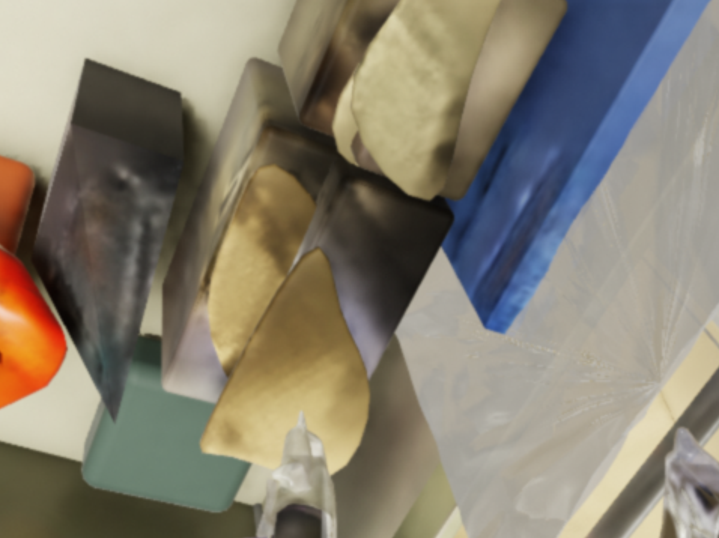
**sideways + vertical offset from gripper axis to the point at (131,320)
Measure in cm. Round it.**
Shift 10 centimetres left and 1 centimetre down.

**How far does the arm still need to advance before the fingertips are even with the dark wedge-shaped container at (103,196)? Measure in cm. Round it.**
Approximately 19 centimetres.

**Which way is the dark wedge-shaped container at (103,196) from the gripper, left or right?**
The dark wedge-shaped container at (103,196)? left.

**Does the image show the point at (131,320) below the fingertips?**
No.

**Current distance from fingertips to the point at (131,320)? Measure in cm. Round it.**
It measures 21 centimetres.

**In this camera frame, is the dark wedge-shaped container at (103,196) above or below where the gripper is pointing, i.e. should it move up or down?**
Up, in the image.

